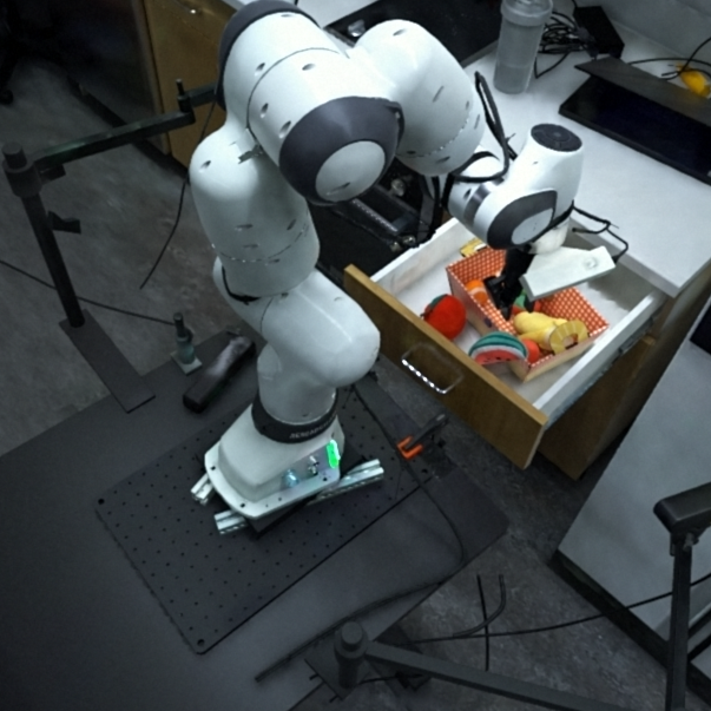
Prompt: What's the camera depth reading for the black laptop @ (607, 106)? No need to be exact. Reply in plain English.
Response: The black laptop @ (607, 106) lies at roughly 168 centimeters from the camera.

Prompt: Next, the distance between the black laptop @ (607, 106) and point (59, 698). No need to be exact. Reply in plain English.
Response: The direct distance between the black laptop @ (607, 106) and point (59, 698) works out to 147 centimeters.

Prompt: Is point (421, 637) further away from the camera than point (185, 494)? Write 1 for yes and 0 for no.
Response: 1

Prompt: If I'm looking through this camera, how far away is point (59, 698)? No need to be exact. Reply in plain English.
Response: The camera is separated from point (59, 698) by 111 centimeters.

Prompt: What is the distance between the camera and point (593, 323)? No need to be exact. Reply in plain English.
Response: The distance between the lens and point (593, 323) is 145 centimeters.

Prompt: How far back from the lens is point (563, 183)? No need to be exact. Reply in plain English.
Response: Seen from the camera, point (563, 183) lies at a depth of 104 centimeters.

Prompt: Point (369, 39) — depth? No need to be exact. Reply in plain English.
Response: In camera coordinates, point (369, 39) has a depth of 75 centimeters.

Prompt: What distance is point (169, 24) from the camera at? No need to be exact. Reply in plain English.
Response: Point (169, 24) lies at roughly 223 centimeters from the camera.

